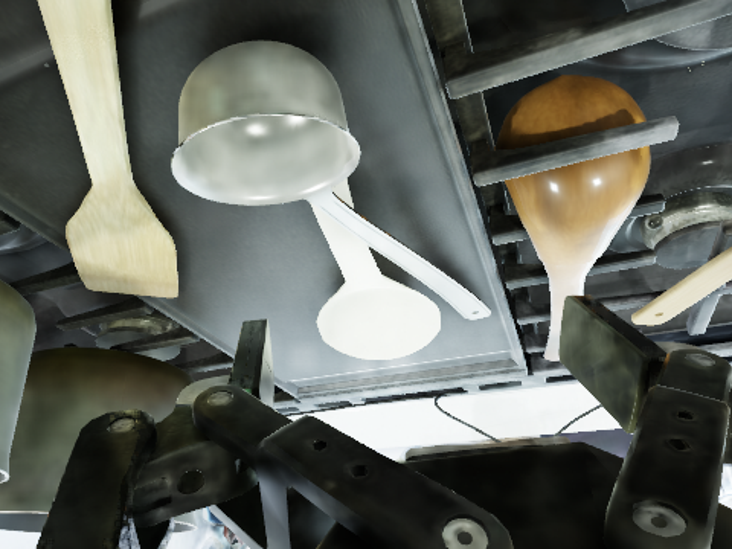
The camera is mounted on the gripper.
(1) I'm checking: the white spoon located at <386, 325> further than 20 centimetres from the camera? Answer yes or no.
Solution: Yes.
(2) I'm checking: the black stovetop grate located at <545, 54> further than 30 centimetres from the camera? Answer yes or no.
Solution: No.
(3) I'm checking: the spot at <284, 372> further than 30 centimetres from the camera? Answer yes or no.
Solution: Yes.
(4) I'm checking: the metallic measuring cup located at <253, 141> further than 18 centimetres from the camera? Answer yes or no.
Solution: Yes.
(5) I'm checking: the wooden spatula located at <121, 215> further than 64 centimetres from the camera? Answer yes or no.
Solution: No.
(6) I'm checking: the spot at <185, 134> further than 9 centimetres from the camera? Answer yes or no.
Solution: Yes.
